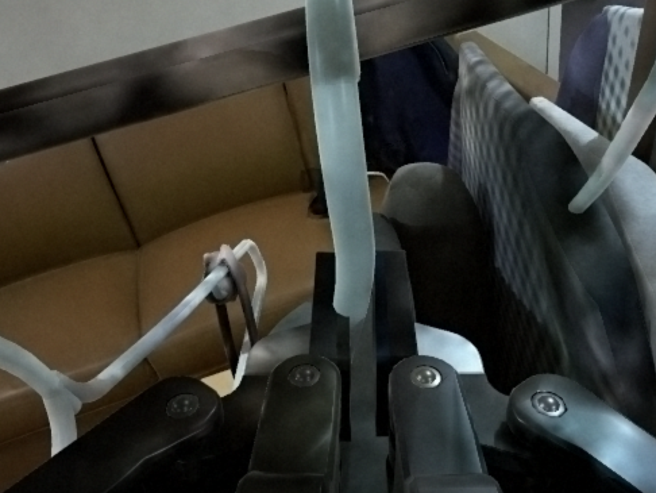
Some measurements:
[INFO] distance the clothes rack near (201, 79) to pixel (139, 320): 156 centimeters.
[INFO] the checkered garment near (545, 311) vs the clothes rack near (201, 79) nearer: The clothes rack.
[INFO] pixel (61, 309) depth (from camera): 169 centimeters.
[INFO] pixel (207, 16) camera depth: 186 centimeters.
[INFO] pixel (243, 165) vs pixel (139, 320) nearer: Pixel (139, 320).
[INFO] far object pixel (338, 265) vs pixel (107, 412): Pixel (107, 412).
